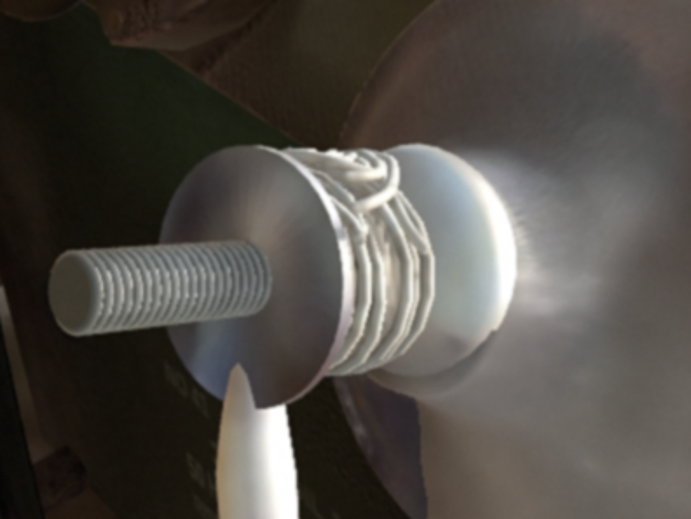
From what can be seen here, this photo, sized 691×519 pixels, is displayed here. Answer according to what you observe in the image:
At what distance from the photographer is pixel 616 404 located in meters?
0.243

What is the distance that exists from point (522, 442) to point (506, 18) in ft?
0.280

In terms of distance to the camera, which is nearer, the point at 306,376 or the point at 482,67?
the point at 306,376

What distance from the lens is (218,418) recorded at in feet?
3.373

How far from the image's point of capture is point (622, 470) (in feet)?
0.813

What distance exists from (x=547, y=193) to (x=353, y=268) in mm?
54

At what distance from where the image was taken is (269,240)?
208 mm

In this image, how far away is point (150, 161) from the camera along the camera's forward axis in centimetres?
91.4

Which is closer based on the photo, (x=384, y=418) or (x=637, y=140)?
(x=637, y=140)

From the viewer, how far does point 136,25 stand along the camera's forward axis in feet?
2.066

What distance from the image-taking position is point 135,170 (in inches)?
37.04

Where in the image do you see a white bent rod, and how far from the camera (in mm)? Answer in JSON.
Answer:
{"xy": [271, 467], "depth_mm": 213}

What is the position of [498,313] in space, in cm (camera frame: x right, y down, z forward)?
(2.6, 0.9, 23.2)

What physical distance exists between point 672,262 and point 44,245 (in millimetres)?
979

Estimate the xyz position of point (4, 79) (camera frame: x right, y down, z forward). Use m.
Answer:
(-0.268, -0.141, 1.059)

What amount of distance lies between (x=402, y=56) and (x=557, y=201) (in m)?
0.070

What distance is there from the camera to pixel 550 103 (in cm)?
25.1

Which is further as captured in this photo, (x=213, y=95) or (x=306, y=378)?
(x=213, y=95)
